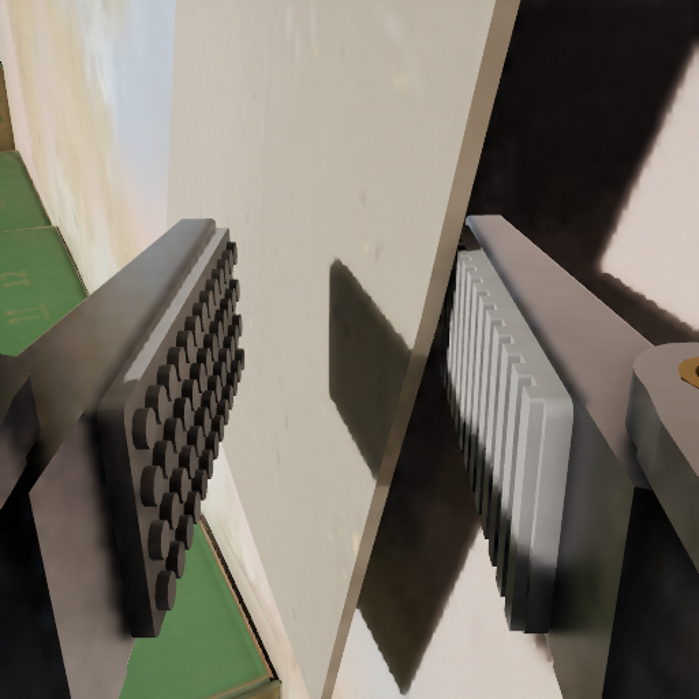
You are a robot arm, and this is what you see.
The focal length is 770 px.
Query: The spot at pixel [613, 438] and the spot at pixel [467, 444]: which is further from the camera?
Result: The spot at pixel [467, 444]
Query: depth from camera for the spot at pixel [380, 578]
Roughly is fine.
Result: Approx. 19 centimeters
Query: Estimate the camera's range to the spot at pixel [133, 610]. Roughly is fine.
Result: Approx. 6 centimeters
Query: am i right that the spot at pixel [63, 119] is further from camera than the spot at pixel [437, 348]
Result: Yes
Query: What depth would a depth sensor at the camera report for the spot at pixel [675, 260]? Roughly is fine.
Result: Approx. 10 centimeters
